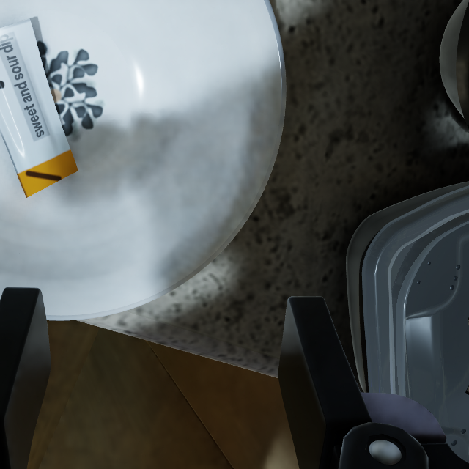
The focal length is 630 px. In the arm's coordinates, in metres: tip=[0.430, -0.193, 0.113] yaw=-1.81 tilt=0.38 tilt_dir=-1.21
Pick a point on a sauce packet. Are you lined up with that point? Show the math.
Sauce packet: pixel (6, 47)
Spot straight below the gripper: (62, 192)
Error right in the image ≈ -0.019 m
Error up in the image ≈ 0.058 m
Image right, in the arm's axes = (cos(yaw), sin(yaw)) = (cos(-1.81), sin(-1.81)) = (-0.237, -0.972)
Image up, in the arm's axes = (-sin(yaw), cos(yaw)) = (0.972, -0.237)
Move = error right × image right + error up × image up = -0.019 × (-0.237, -0.972) + 0.058 × (0.972, -0.237) = (0.061, 0.005) m
Goal = tip + move = (0.430, -0.193) + (0.061, 0.005) = (0.491, -0.188) m
Distance to move = √(0.061² + 0.005²) = 0.061 m
Lined up (within 0.02 m)? 0.061 ≥ 0.02, so no
